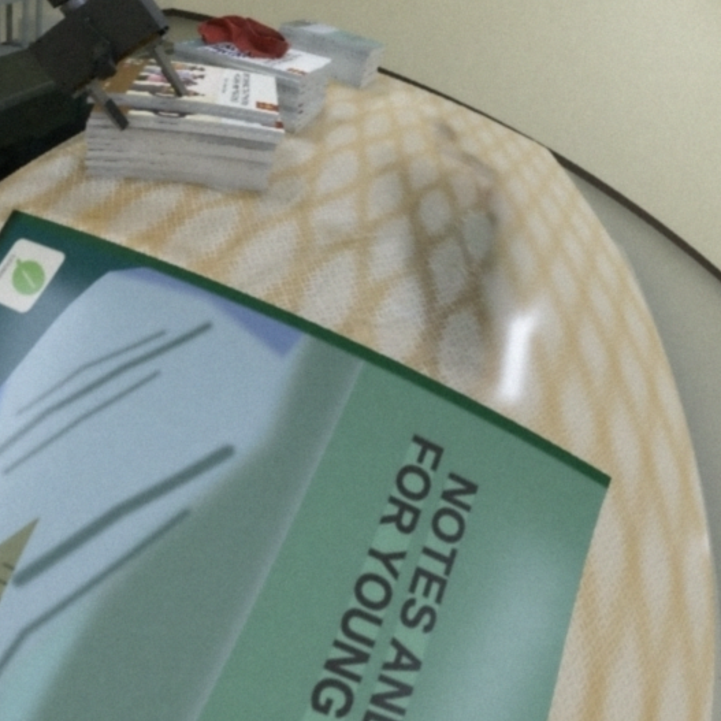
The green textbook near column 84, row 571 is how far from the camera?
Approximately 12.0 centimetres

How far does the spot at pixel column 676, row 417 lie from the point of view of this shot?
Approximately 77.2 centimetres

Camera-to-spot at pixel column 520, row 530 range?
Approximately 17.5 centimetres

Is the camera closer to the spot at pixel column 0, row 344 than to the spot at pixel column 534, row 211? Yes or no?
Yes

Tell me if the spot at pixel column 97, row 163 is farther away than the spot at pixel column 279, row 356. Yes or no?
Yes

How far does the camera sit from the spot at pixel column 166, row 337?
Approximately 17.2 centimetres

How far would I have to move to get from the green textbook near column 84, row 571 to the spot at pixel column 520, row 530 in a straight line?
Approximately 14.6 centimetres

